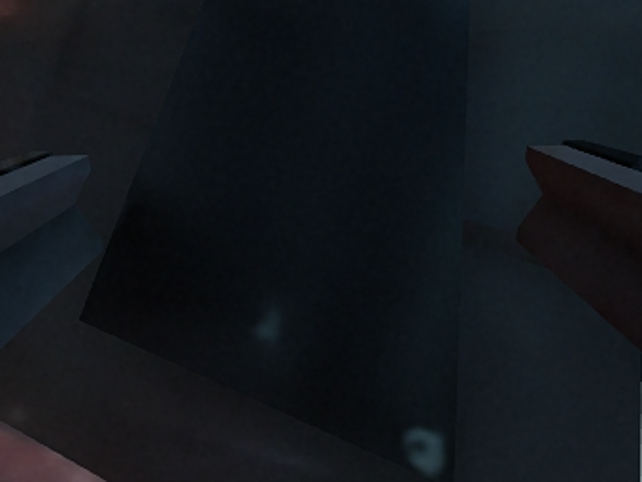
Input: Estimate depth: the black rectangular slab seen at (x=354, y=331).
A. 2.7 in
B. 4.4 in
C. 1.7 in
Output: B
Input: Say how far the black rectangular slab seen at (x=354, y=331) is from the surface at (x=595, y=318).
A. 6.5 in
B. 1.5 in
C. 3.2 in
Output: C
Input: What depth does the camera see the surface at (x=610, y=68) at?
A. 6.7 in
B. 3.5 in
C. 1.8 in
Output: A
